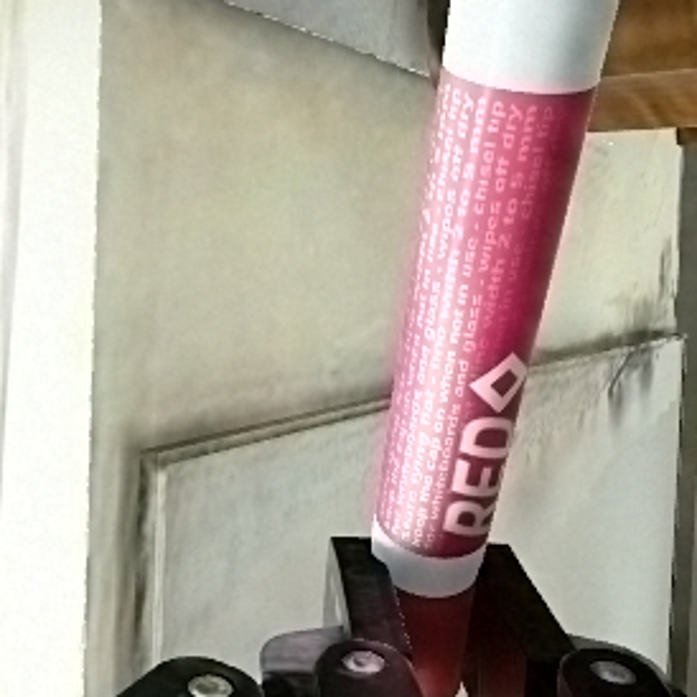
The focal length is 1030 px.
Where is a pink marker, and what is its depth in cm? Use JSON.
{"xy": [489, 136], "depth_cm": 11.7}
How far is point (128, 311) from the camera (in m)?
0.849
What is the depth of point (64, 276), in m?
0.830
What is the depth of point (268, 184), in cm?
102.1
